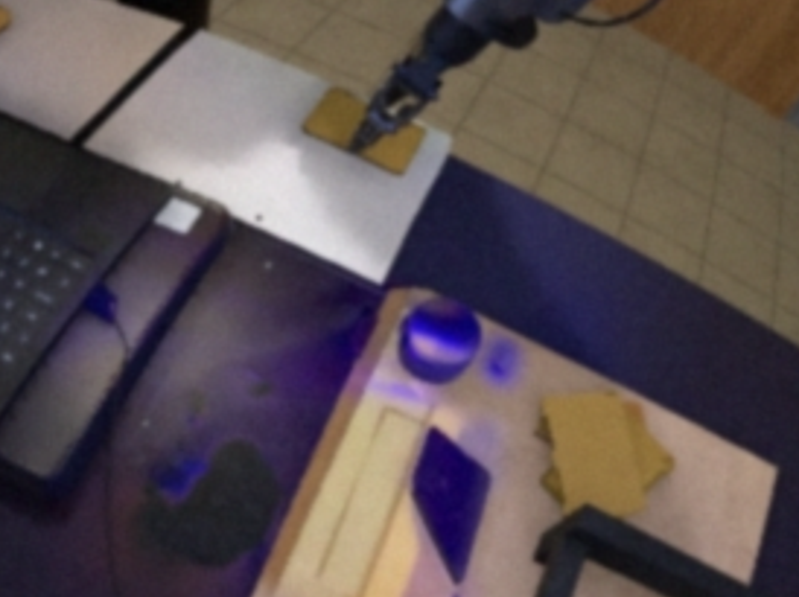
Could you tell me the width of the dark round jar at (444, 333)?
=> Approx. 0.057 meters.
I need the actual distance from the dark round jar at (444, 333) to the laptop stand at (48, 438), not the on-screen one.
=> Approx. 0.298 meters.
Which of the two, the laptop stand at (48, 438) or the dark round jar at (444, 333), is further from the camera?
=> The dark round jar.
